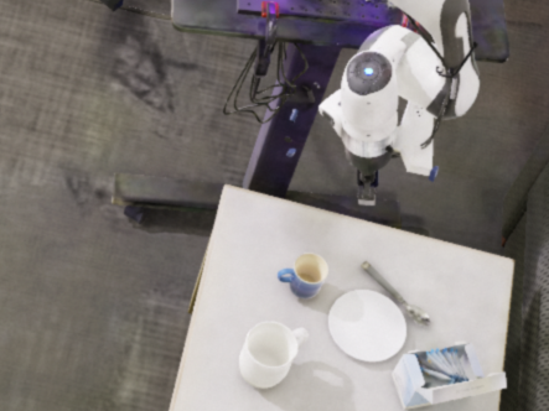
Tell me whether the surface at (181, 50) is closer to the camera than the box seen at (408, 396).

No.

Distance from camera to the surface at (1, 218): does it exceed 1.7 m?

Yes.

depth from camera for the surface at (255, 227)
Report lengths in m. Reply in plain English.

Measured from the camera, the surface at (255, 227) is 2.63 m away.

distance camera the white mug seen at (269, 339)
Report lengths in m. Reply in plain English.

The distance between the lens and the white mug seen at (269, 339) is 2.47 m.

